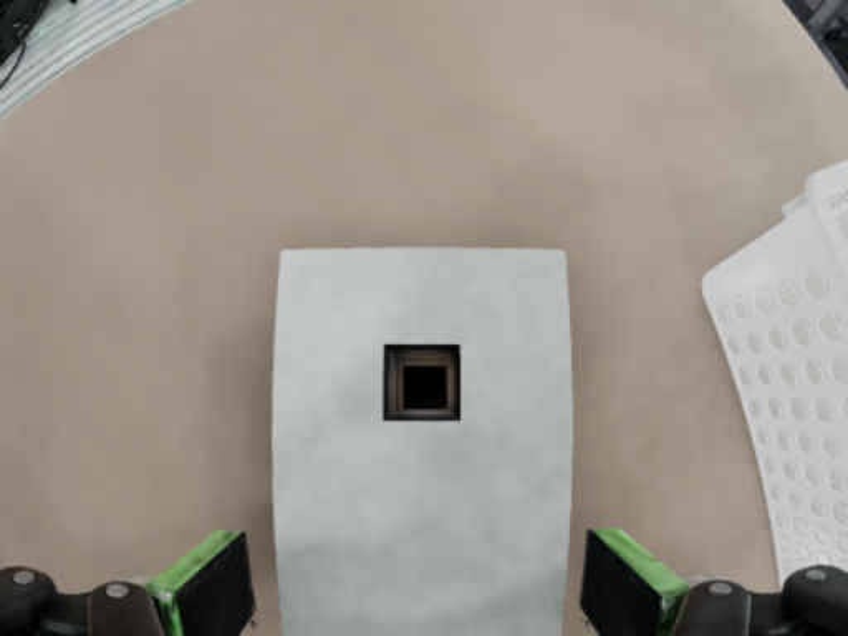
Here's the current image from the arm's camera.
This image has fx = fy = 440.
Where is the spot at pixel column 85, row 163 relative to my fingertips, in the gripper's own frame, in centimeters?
15.7 to the left, 14.2 up and 3.2 forward
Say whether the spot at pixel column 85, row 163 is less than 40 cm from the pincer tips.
Yes
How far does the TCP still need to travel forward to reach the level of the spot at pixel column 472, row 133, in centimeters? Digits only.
3.1
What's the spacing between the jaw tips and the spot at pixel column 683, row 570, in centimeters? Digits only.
10.2
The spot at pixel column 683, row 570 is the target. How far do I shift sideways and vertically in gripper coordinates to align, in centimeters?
9.6 to the right and 2.6 down
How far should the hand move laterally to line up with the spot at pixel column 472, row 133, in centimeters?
1.9 to the right
